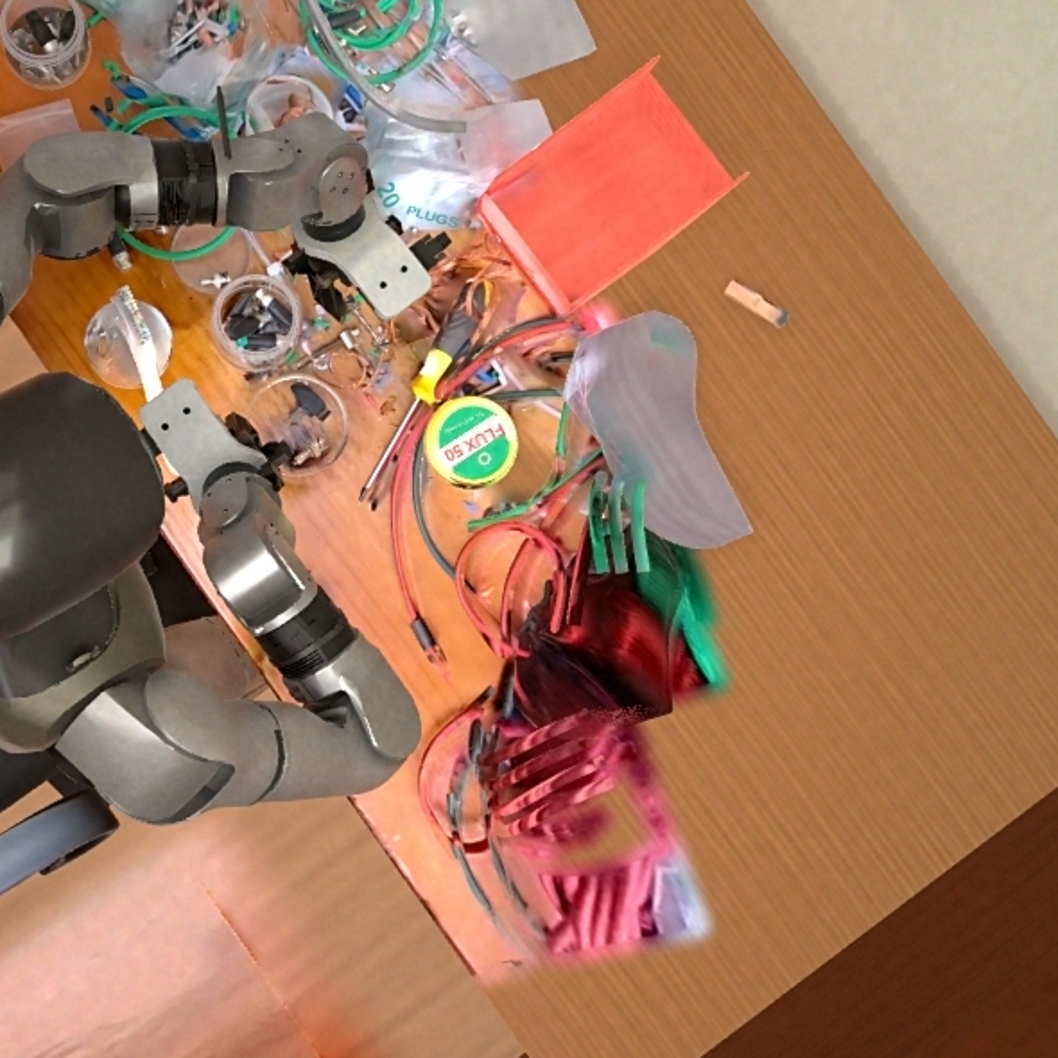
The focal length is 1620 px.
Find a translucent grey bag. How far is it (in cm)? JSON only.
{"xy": [632, 357], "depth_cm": 127.5}
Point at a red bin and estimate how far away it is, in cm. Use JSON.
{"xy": [632, 194], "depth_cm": 134.1}
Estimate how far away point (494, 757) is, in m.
1.279
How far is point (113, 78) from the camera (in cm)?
131.2
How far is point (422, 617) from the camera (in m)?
1.301
